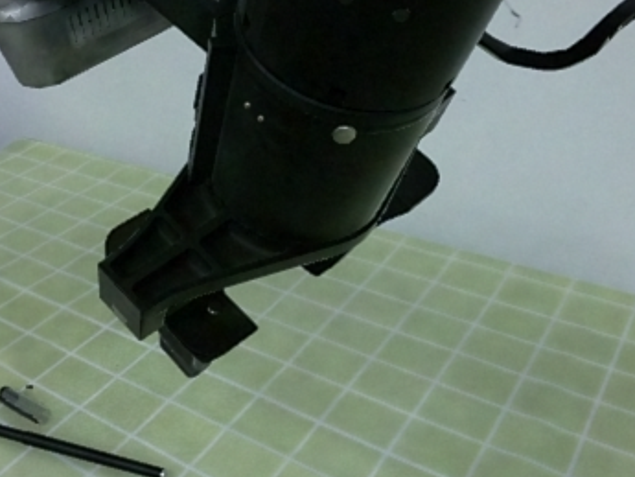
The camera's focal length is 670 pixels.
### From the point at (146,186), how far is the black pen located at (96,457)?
They're about 392mm apart.

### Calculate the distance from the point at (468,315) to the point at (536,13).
About 216mm.

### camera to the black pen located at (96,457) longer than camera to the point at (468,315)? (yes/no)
no

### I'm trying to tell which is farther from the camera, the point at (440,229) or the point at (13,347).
The point at (440,229) is further.

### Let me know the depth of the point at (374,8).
Maybe 144mm.

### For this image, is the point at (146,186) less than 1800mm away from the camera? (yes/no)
yes

